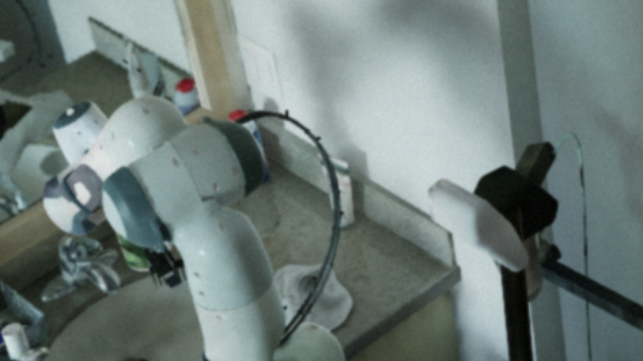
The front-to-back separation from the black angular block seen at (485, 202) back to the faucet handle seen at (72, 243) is 0.96 m.
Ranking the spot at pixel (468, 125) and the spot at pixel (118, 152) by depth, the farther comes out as the spot at pixel (468, 125).
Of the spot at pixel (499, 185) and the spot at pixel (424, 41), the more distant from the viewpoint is the spot at pixel (424, 41).
